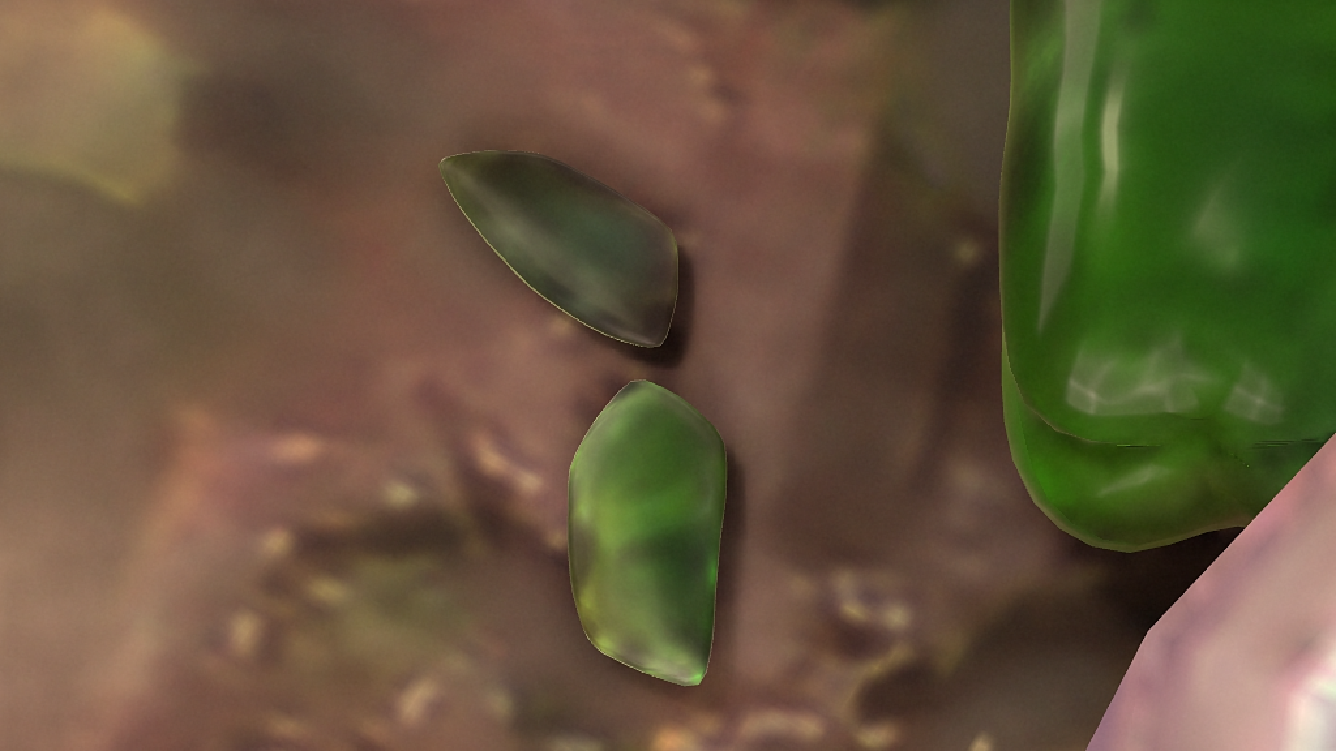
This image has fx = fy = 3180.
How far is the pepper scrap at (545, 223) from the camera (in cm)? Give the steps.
True size: about 4.7 cm
Opposite edges: (441, 161), (675, 302)
Apparent size = sqrt((675 - 441)^2 + (302 - 161)^2) = 273 px
Depth = focal length * true size / apparent size = 3180 * 4.7 / 273 = 54.7 cm
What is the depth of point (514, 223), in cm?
53.8
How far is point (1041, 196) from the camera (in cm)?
46.5
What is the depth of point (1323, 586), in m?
0.224
